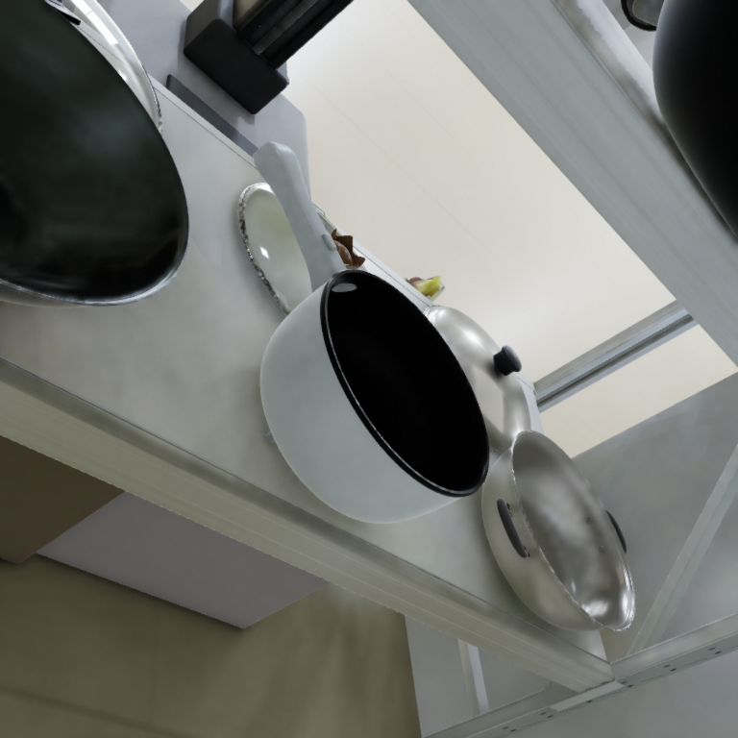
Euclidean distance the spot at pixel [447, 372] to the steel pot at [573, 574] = 38.9 centimeters
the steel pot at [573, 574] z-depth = 115.0 centimeters
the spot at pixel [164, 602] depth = 108.8 centimeters
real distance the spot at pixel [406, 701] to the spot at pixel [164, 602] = 46.5 centimeters
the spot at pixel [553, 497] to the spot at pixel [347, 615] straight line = 38.3 centimeters
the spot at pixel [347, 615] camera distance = 135.5 centimeters
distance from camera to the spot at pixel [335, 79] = 258.9 centimeters
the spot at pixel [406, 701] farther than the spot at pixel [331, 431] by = 62.9 centimeters
